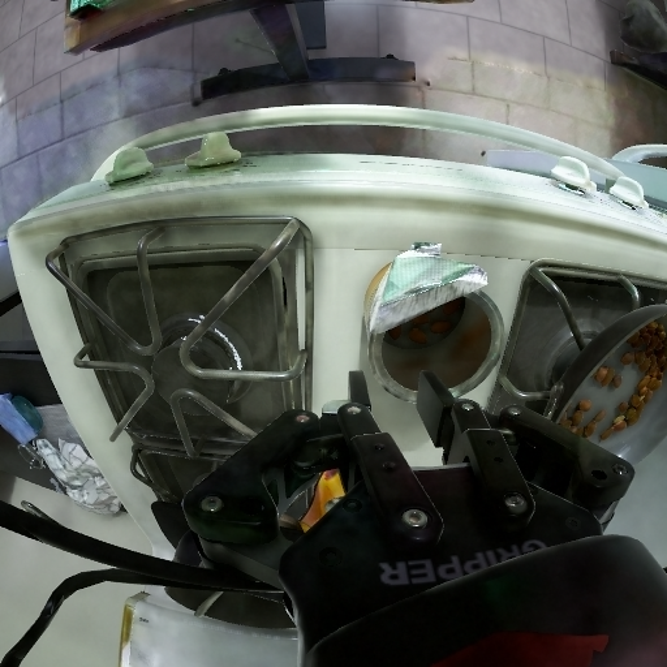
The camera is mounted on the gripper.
- deeper object, the spot at pixel (x=404, y=17) vs the burner knob near (x=137, y=162): spot at pixel (x=404, y=17)
- deeper object, the spot at pixel (x=8, y=137) vs the open can near (x=399, y=369): spot at pixel (x=8, y=137)
- deeper object, the checkered cloth near (x=102, y=495) vs the grate near (x=308, y=242): checkered cloth
- deeper object, the spot at pixel (x=580, y=55) vs the curved rail near (x=271, y=121): spot at pixel (x=580, y=55)
